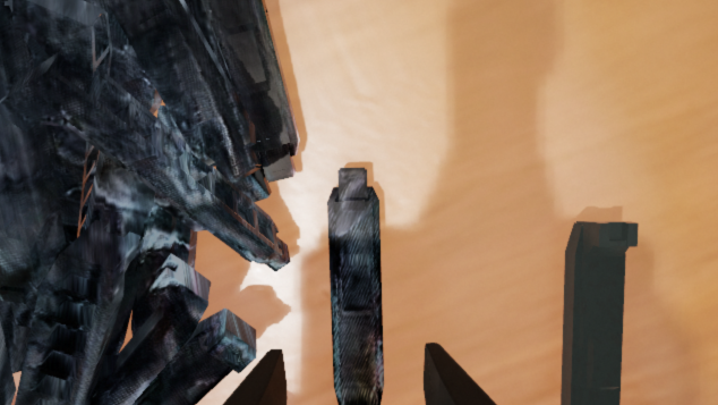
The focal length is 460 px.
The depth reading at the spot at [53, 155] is 112 mm.
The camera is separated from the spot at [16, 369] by 126 mm.
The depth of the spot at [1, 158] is 99 mm.
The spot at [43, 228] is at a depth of 107 mm.
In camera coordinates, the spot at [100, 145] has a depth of 96 mm.
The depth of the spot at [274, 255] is 129 mm.
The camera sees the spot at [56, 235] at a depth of 111 mm.
